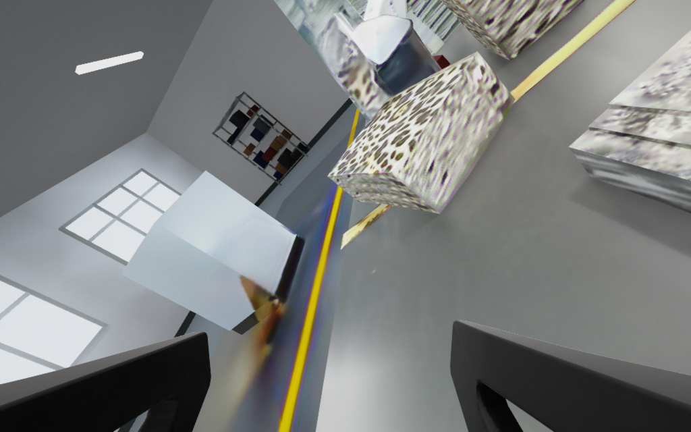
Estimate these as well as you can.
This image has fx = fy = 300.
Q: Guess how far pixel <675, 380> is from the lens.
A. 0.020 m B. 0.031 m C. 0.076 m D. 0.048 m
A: B
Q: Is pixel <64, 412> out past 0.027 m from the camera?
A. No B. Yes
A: B
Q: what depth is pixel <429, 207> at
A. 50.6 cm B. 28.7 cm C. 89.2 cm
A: B
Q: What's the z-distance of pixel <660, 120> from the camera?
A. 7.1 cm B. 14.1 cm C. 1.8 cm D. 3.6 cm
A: B
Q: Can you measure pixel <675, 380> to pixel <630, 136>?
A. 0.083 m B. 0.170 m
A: B
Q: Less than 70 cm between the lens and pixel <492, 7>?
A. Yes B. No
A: A
